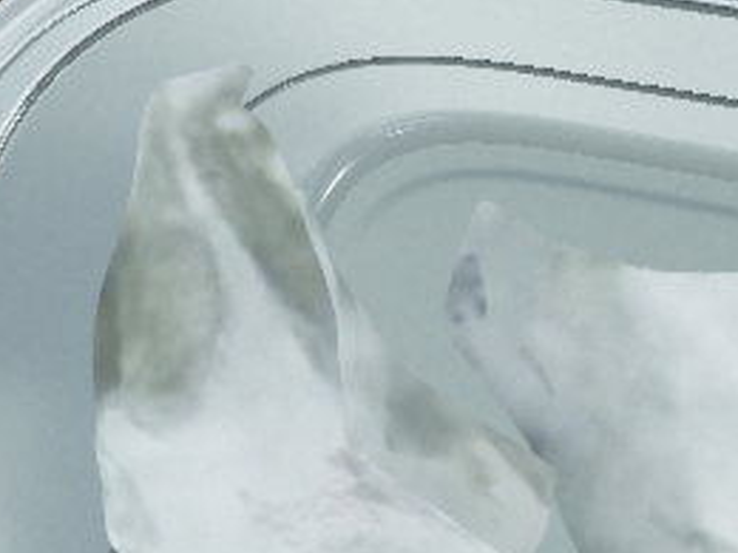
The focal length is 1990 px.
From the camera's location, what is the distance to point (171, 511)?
10.48 inches

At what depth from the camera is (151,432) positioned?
0.832 feet

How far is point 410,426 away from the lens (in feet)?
0.900

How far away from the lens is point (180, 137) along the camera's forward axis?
0.246m

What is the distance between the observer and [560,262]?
0.930ft

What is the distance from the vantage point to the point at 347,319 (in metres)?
0.256

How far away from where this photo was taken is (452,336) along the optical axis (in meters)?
0.302

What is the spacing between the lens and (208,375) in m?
0.250
